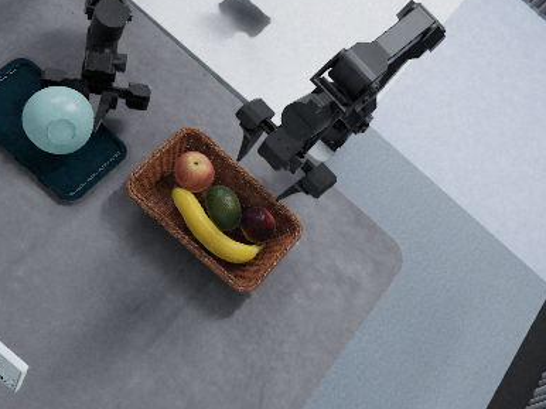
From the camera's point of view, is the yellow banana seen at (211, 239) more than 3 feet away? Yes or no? yes
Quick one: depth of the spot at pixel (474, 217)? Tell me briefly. It's roughly 9.1 feet from the lens.
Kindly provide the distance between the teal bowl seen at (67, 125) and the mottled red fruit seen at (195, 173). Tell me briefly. Around 0.8 feet.
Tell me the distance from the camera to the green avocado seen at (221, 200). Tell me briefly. Estimated at 4.9 feet.
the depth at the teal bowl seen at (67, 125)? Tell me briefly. Close to 4.7 feet.
